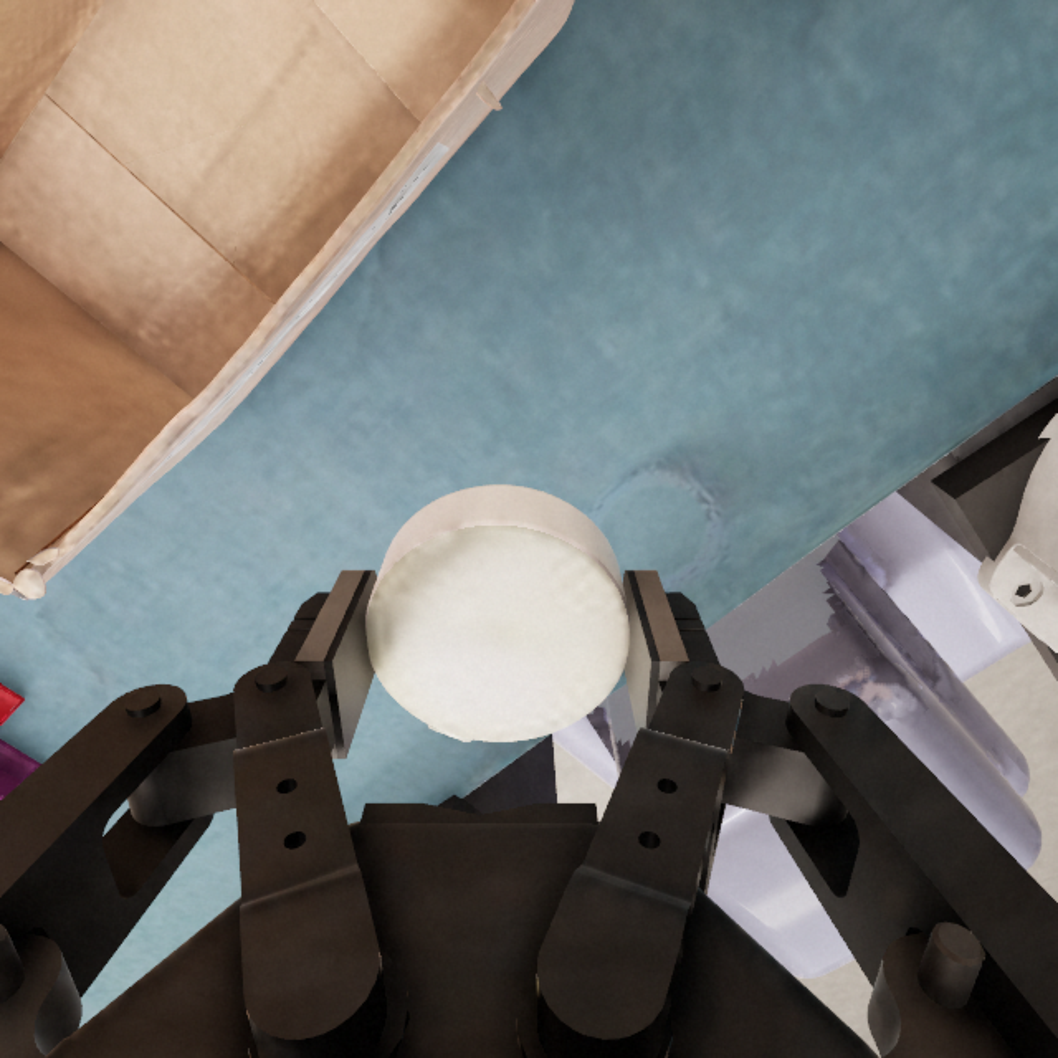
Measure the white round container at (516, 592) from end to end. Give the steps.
True size ≈ 5.3 cm
Endpoints: (366, 613), (627, 613)
Size in the image = 627 - 366 = 261 px
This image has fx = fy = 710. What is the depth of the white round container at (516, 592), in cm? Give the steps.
Distance from the camera = focal length * true size / size in the image = 710 * 5.3 / 261 = 14.4 cm
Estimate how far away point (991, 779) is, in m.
0.431
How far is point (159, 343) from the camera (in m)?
0.316
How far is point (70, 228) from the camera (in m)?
0.294
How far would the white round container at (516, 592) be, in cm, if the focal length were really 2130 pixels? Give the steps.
Distance from the camera = focal length * true size / size in the image = 2130 * 5.3 / 261 = 43.3 cm
